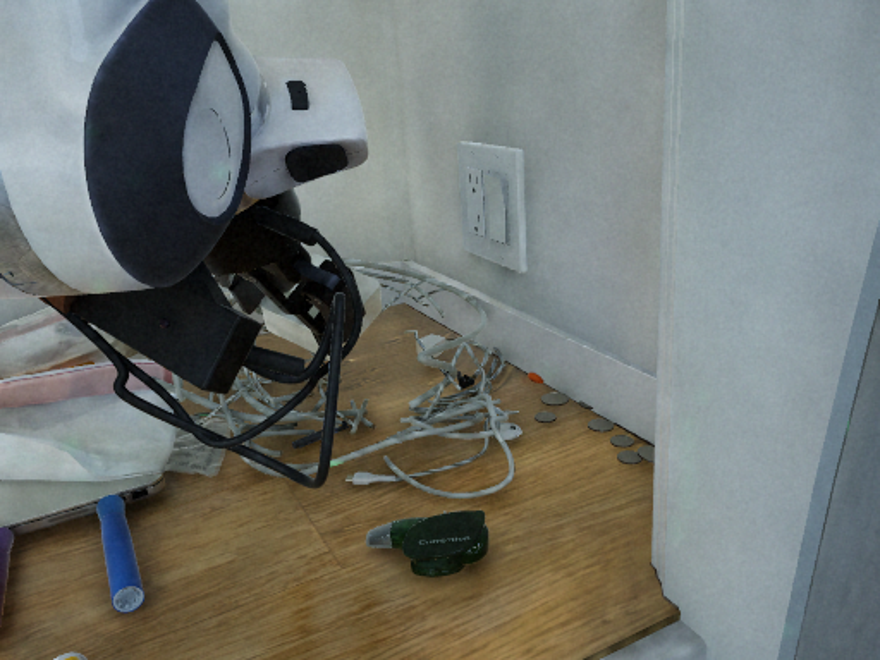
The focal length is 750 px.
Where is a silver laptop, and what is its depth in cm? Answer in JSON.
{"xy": [30, 504], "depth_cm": 53.4}
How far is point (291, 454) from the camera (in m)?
0.612
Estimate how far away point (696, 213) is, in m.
0.339
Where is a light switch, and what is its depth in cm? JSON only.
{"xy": [495, 196], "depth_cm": 70.5}
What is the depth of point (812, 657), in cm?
10.5
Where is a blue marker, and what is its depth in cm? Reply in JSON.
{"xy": [122, 598], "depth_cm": 44.7}
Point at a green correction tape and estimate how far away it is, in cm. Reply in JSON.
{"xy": [459, 533], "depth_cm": 45.9}
